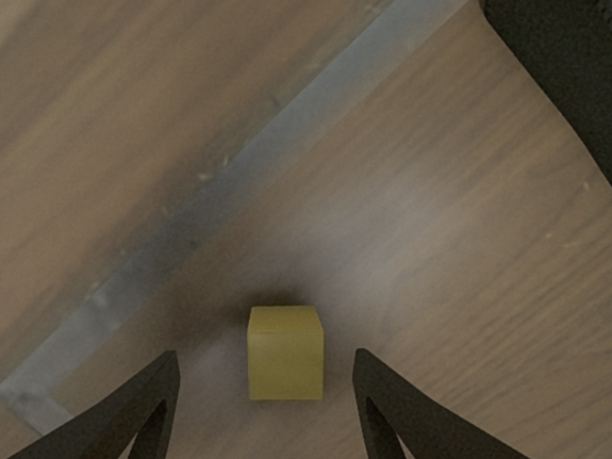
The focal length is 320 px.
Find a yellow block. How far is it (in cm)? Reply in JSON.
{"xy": [290, 360], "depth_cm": 10.9}
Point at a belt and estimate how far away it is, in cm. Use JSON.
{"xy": [589, 65], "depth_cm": 10.2}
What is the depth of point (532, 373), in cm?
13.7
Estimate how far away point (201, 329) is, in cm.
13.5
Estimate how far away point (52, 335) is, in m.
0.14
